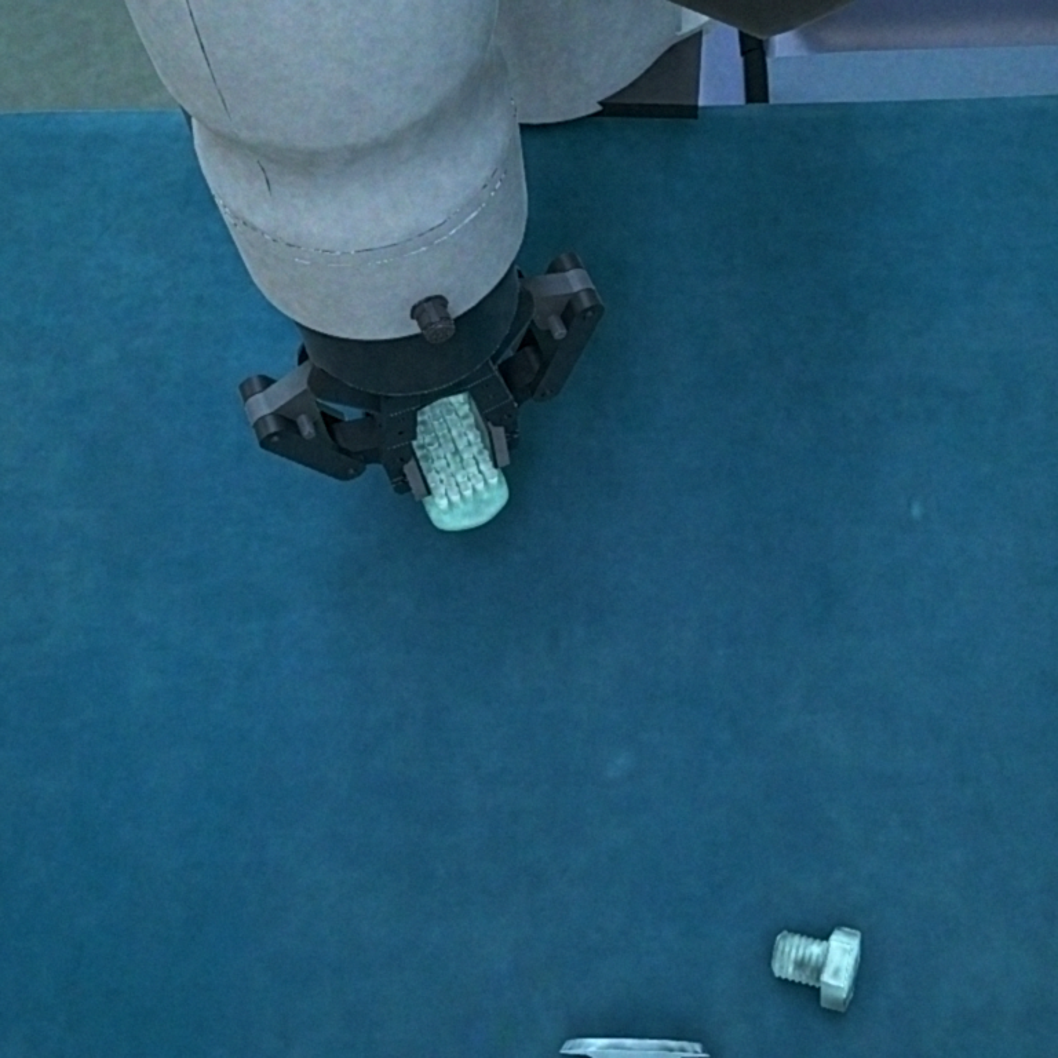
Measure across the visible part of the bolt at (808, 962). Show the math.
Actual size: about 3.3 cm
Edge pixels: (773, 955), (856, 972)
Size in the image = sqrt((856 - 773)^2 + (972 - 955)^2) = 85 px
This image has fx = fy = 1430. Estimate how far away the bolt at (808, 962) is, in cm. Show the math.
Depth = focal length * actual size / size in the image = 1430 * 3.3 / 85 = 55.5 cm
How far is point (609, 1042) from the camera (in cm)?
51.6
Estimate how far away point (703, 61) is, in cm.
118.4
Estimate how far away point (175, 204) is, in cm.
74.0
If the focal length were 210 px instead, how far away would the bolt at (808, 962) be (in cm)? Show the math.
Depth = focal length * actual size / size in the image = 210 * 3.3 / 85 = 8.2 cm
